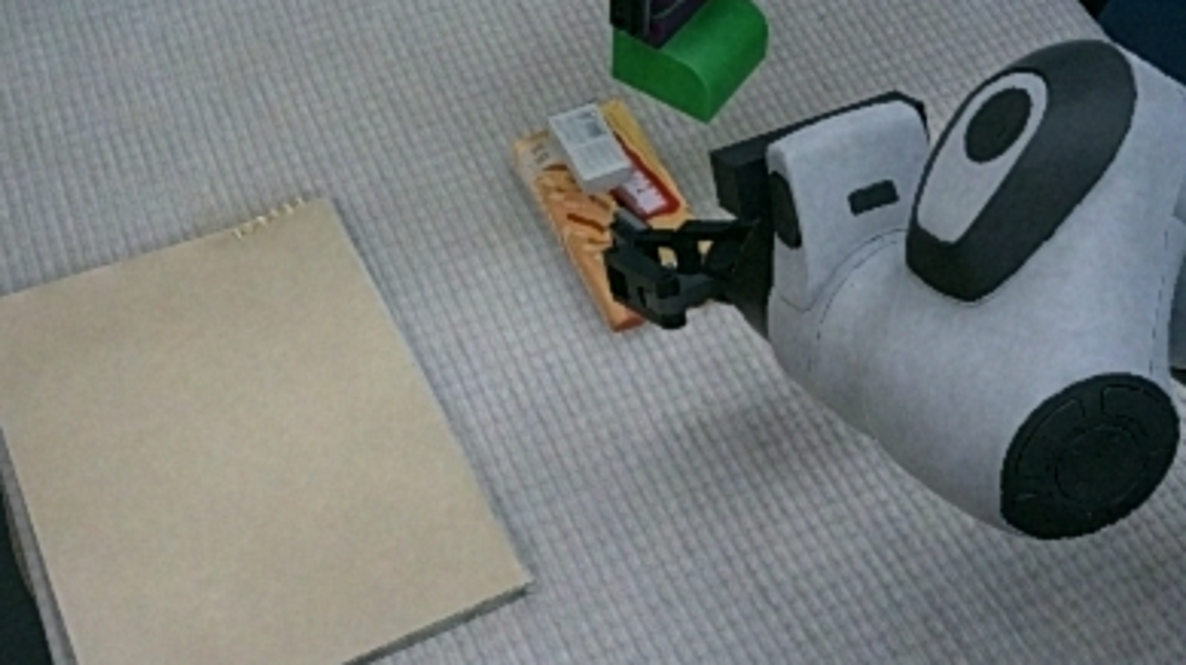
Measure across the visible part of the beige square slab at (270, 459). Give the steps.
Actual span: about 21.5 cm
Opposite edges: (37, 538), (438, 404)
Span in pixels = sqrt((438 - 37)^2 + (538 - 404)^2) = 423 px
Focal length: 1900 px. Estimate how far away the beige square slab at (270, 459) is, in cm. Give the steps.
Depth = focal length * actual span / span in pixels = 1900 * 21.5 / 423 = 96.6 cm
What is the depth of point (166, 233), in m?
1.100
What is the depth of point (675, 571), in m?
0.973
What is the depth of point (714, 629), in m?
0.953
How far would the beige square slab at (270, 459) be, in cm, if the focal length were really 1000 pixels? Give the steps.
Depth = focal length * actual span / span in pixels = 1000 * 21.5 / 423 = 50.8 cm
